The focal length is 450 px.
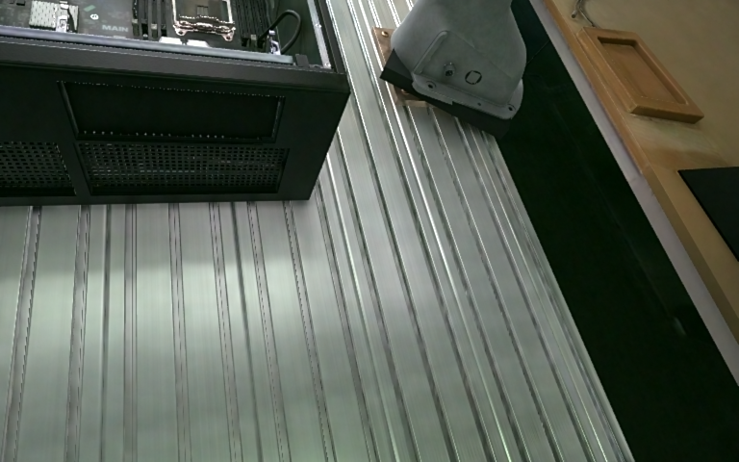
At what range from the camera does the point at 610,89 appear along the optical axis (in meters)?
1.031

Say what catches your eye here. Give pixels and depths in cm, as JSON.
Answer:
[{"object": "tan tray", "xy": [637, 94], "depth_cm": 104.1}]

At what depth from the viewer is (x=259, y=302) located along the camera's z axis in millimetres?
448

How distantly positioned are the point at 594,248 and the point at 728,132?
2.691ft

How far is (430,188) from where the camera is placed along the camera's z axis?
61.5 centimetres

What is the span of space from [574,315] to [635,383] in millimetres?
306

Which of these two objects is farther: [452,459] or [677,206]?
[677,206]

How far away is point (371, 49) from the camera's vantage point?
0.700 m

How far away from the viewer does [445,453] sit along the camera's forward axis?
0.436 meters

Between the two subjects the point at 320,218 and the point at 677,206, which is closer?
the point at 320,218

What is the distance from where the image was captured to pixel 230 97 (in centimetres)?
36.3

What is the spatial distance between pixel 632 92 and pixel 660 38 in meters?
0.415

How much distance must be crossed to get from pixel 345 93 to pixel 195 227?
8.41 inches

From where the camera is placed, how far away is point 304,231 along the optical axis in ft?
1.655

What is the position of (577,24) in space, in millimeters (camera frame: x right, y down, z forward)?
(528, -523, 1135)

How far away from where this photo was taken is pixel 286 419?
40.5 centimetres

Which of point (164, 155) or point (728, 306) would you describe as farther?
point (728, 306)

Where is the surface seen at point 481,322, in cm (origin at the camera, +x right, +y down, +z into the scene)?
(13.1, 10.7, 52.3)
